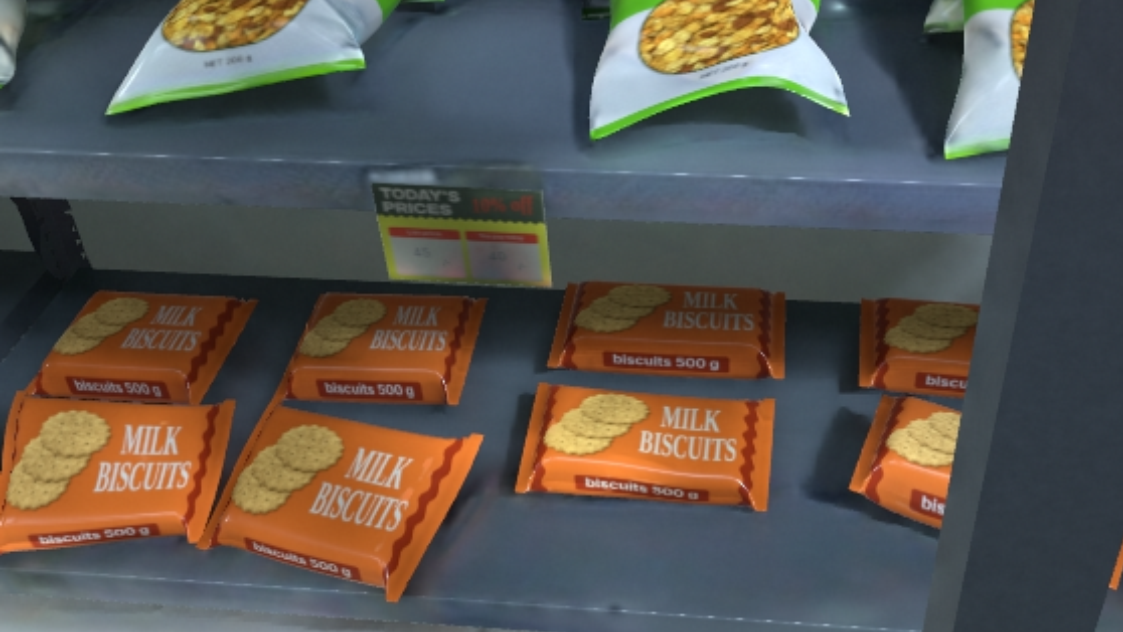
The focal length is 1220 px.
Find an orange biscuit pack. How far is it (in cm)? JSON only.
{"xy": [405, 337], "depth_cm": 109.3}
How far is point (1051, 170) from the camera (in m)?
0.277
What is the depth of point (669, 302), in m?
1.123
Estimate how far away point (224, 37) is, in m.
0.714
